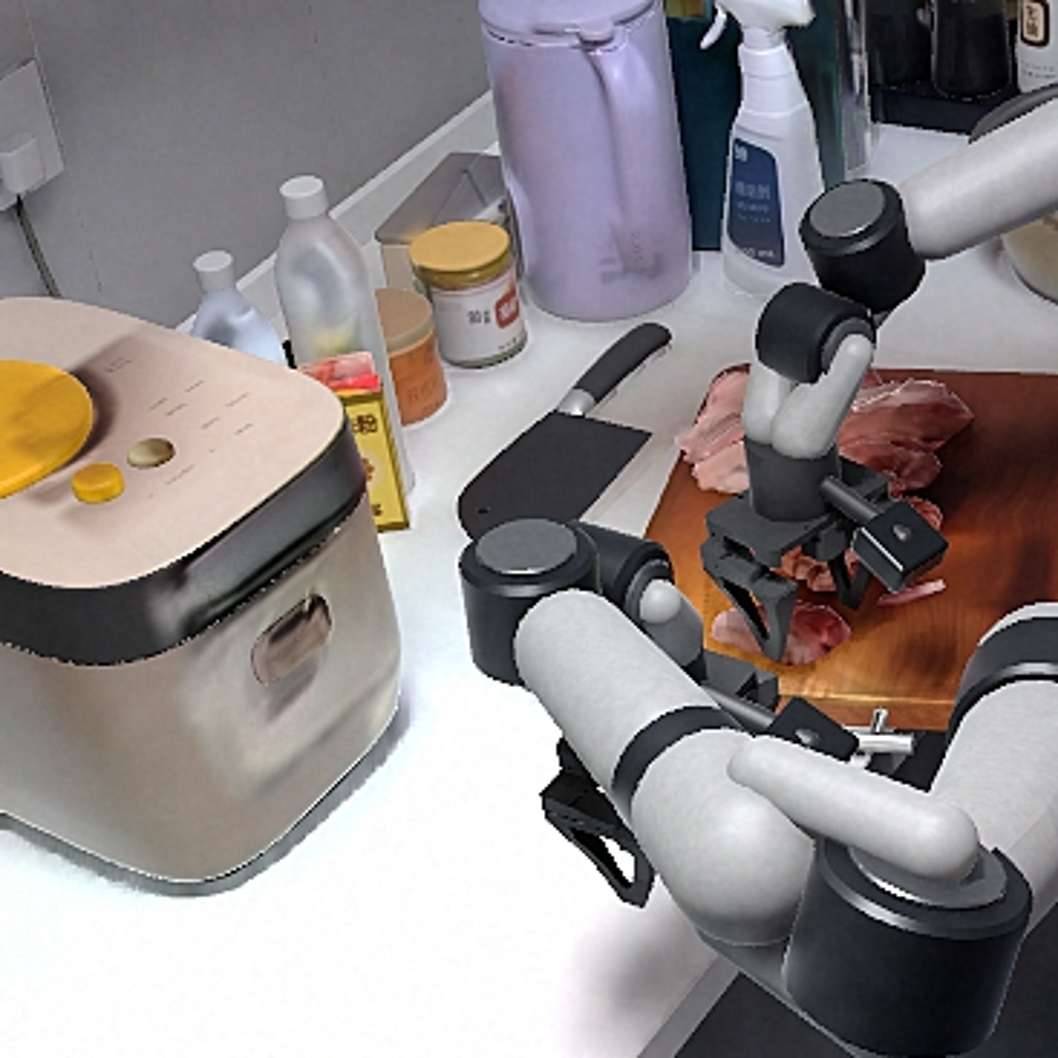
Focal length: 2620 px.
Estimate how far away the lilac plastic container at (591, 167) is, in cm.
204.9
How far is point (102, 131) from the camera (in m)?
1.935
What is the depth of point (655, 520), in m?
1.812
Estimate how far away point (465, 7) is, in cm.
229.7
